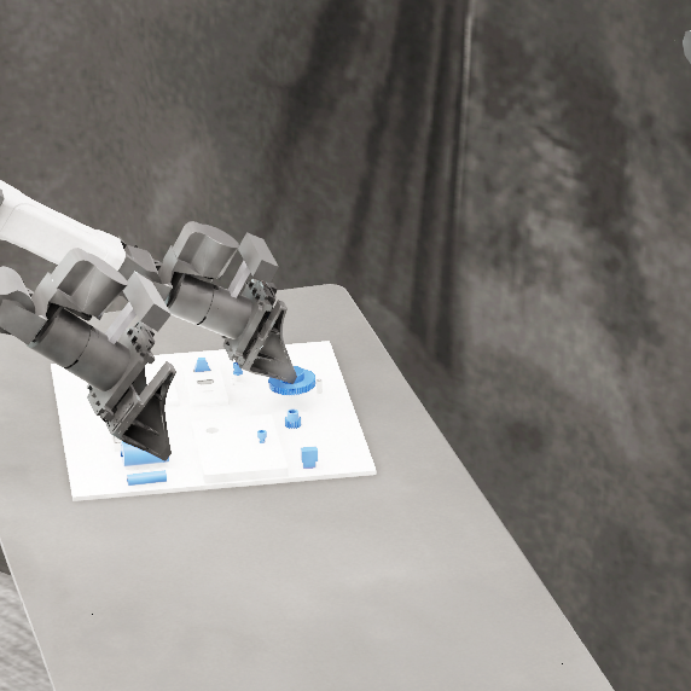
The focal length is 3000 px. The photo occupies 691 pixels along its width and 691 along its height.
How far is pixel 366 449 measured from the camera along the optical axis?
3.839 metres

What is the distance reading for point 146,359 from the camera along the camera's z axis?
10.849 feet

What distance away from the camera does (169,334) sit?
4173 millimetres

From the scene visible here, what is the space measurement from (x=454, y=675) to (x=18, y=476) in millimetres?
723

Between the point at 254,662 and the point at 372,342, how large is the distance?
0.843 metres

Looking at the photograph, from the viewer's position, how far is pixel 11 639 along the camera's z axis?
4873 mm

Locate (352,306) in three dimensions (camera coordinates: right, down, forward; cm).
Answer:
(0.9, -5.6, 424.7)

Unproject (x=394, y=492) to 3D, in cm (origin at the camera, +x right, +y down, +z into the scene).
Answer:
(6.1, 18.3, 375.0)

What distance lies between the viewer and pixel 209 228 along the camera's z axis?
3830 mm

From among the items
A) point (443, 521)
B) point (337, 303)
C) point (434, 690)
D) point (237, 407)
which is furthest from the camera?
point (337, 303)

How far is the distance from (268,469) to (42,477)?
0.288 meters

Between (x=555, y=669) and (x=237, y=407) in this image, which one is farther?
(x=237, y=407)

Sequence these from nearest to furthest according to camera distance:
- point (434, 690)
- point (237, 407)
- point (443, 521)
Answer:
point (434, 690)
point (443, 521)
point (237, 407)

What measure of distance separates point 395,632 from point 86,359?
0.489 meters

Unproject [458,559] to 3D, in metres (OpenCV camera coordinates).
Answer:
(0.135, 0.257, 3.595)

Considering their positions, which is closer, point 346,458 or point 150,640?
point 150,640

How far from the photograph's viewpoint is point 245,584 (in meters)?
3.550

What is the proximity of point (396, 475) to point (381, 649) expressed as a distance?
0.418 meters

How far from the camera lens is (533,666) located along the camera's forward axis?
3.377m

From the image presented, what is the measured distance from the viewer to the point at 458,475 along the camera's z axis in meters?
3.788

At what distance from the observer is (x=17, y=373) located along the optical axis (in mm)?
4066

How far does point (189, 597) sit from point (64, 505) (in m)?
0.281

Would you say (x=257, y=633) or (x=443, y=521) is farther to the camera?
(x=443, y=521)
